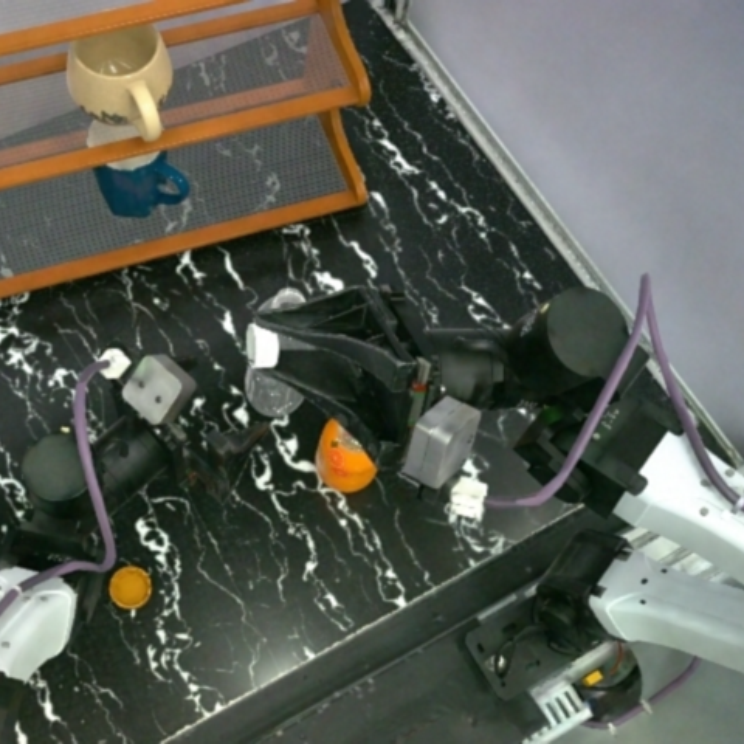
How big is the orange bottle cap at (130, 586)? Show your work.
Actual size ≈ 4.1 cm
Edges: (130, 567), (130, 609)
Apparent size = 609 − 567 = 42 px
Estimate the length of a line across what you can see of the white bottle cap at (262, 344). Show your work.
Actual size ≈ 2.6 cm
Edges: (262, 328), (262, 367)
Apparent size = 367 − 328 = 39 px
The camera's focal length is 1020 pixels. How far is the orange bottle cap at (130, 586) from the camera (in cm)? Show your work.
Distance = focal length × actual size ÷ apparent size = 1020 × 4.1 ÷ 42 = 99.6 cm
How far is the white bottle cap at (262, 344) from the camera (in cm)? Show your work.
Distance = focal length × actual size ÷ apparent size = 1020 × 2.6 ÷ 39 = 68.0 cm
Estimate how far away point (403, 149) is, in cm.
124.5
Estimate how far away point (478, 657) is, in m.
0.973
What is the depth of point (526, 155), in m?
1.277
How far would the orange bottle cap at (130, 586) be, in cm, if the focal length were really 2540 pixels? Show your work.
Distance = focal length × actual size ÷ apparent size = 2540 × 4.1 ÷ 42 = 248.0 cm
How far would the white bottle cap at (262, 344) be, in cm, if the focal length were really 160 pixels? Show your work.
Distance = focal length × actual size ÷ apparent size = 160 × 2.6 ÷ 39 = 10.7 cm
